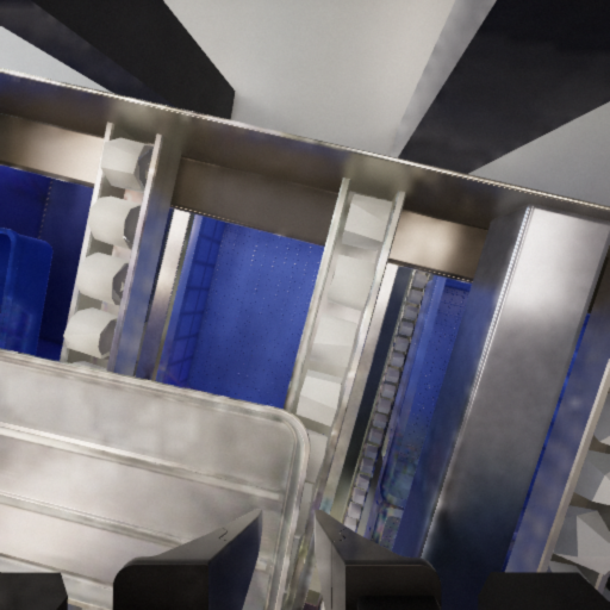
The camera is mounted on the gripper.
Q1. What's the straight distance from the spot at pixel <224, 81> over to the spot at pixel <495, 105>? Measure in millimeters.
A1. ~731 mm

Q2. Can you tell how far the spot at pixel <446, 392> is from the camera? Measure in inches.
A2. ~7.7 in

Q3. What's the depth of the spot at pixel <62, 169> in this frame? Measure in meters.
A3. ~0.250 m

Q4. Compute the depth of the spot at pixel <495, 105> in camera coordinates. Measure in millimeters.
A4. ~344 mm

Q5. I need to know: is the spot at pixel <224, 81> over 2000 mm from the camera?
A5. no

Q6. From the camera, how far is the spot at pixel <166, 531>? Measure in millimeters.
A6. ~204 mm

